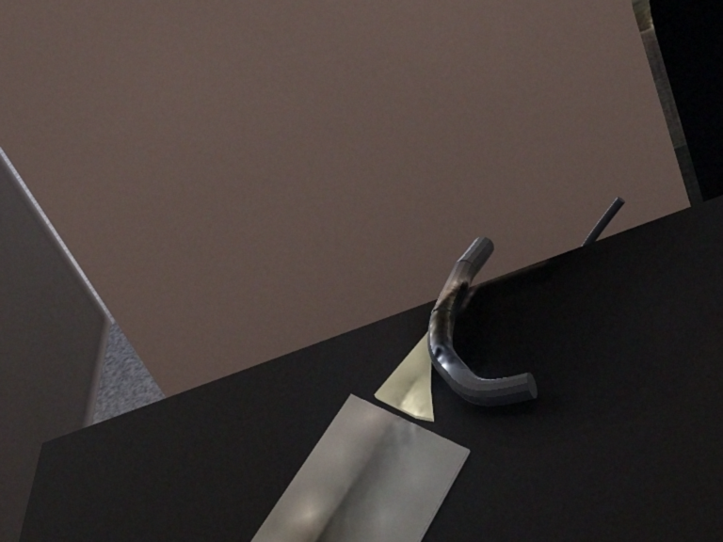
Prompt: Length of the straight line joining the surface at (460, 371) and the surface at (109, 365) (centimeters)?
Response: 137

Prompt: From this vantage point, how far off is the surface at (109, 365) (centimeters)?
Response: 182

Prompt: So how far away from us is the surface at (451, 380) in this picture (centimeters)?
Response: 53

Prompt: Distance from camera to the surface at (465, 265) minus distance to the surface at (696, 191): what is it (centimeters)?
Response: -23

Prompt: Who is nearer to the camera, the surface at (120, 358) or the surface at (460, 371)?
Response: surface at (460, 371)

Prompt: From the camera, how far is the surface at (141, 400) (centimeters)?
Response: 172

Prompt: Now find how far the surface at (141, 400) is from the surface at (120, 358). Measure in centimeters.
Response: 13

